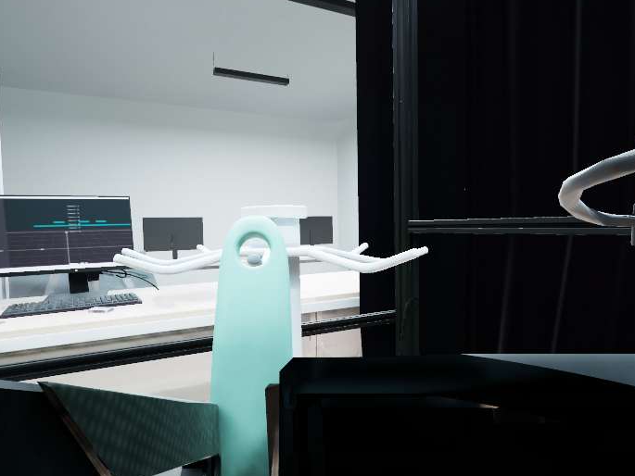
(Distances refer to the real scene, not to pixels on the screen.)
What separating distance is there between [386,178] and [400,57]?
414 mm

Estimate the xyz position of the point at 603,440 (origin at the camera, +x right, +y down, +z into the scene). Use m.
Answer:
(0.010, 0.007, 0.014)

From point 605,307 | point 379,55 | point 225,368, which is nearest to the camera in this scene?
point 225,368

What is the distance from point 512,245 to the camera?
144.1 centimetres

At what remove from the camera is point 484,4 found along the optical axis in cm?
153.0

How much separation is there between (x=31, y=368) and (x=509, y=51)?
1.772 metres

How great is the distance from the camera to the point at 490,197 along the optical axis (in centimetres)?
153.5

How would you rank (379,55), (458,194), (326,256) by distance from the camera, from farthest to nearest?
(458,194) → (379,55) → (326,256)

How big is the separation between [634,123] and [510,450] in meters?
1.403

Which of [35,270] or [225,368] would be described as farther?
[35,270]

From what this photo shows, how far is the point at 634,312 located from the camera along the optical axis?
3.441 feet

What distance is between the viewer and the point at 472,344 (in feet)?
5.308

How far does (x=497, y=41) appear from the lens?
150.7cm

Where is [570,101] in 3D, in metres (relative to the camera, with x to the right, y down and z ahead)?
(0.794, -0.429, 1.268)

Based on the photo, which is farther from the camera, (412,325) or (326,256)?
(412,325)

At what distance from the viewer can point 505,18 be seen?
1476 millimetres

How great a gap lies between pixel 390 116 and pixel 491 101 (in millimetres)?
388

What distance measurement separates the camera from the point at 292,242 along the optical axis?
14.3 cm

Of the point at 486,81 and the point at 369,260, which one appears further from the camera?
the point at 486,81

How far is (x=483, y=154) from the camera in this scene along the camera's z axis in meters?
1.547

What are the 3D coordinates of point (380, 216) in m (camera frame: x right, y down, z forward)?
(0.237, -0.081, 1.497)

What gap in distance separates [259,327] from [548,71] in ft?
5.082

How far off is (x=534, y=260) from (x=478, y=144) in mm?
504
